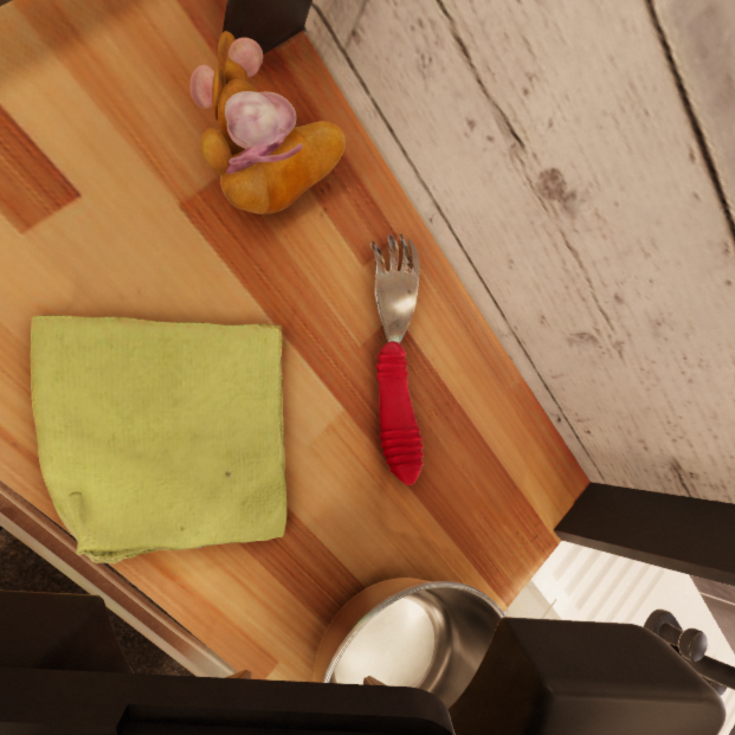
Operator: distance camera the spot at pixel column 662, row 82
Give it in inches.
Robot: Roughly 6.1in.
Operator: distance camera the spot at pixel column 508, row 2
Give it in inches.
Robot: Roughly 6.7in.
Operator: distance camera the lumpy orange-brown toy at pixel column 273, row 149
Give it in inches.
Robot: Roughly 7.3in.
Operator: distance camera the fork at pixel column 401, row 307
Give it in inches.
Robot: Roughly 8.9in.
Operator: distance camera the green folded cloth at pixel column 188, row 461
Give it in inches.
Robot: Roughly 6.6in.
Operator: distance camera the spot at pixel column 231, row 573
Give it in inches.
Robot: Roughly 6.9in.
